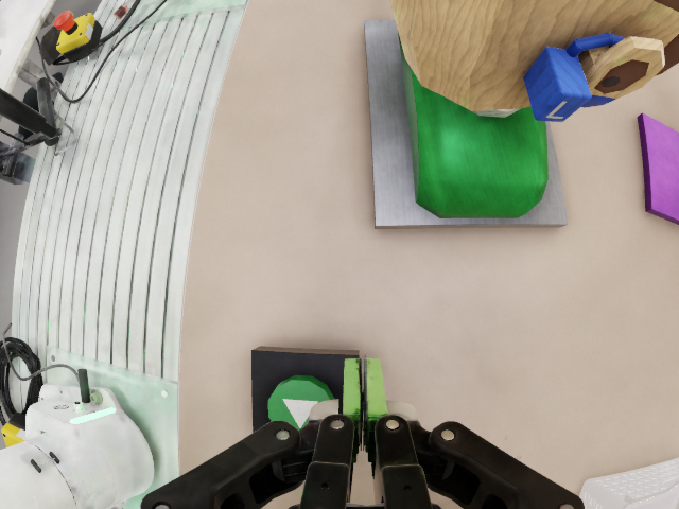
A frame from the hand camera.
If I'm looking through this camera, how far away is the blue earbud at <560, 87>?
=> 93mm
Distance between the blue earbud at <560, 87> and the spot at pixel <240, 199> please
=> 241mm
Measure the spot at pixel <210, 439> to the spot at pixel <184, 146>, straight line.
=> 378mm
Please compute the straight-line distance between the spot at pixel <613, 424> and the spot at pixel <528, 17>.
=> 341mm
